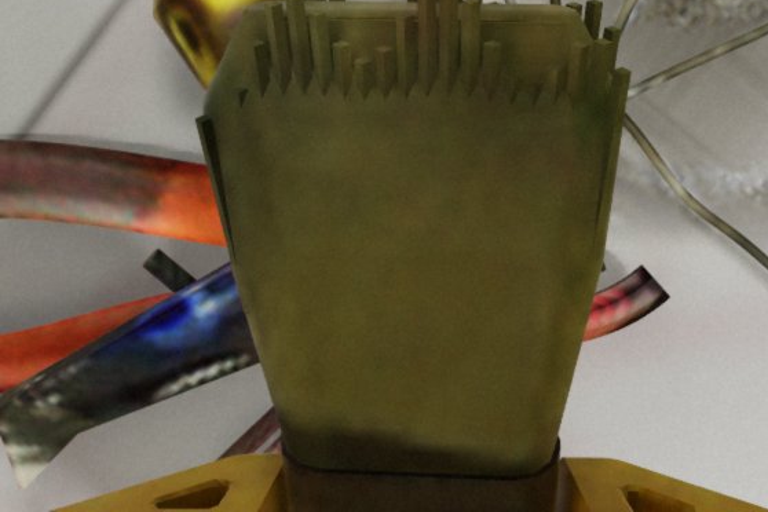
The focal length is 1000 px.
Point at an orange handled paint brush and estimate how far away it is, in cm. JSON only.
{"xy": [380, 263], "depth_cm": 7.3}
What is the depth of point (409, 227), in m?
0.071
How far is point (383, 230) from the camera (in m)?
0.071
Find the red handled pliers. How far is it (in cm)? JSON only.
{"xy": [200, 313], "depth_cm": 23.4}
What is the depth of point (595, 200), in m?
0.071
